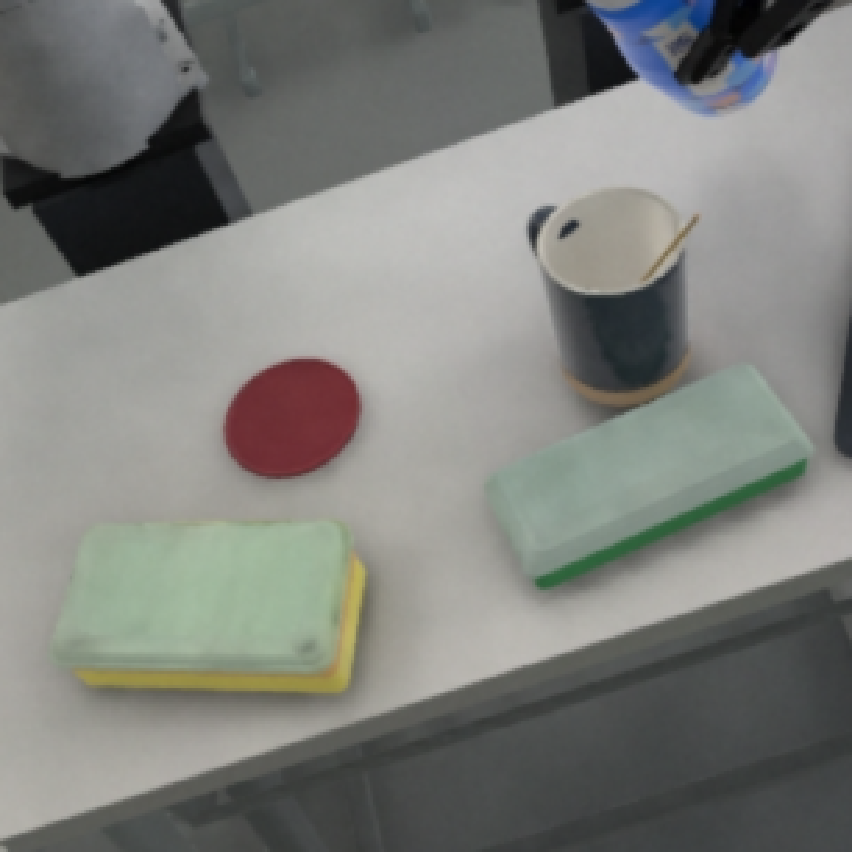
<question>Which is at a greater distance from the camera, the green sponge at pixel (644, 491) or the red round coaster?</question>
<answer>the red round coaster</answer>
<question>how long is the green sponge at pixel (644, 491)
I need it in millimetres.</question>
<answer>about 161 millimeters</answer>
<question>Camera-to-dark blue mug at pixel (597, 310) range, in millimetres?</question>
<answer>about 582 millimeters</answer>
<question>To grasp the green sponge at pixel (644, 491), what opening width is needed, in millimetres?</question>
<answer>about 69 millimeters</answer>
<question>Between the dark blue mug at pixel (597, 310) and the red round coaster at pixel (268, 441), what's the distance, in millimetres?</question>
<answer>about 229 millimeters</answer>
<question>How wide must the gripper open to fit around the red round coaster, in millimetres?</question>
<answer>about 89 millimeters</answer>
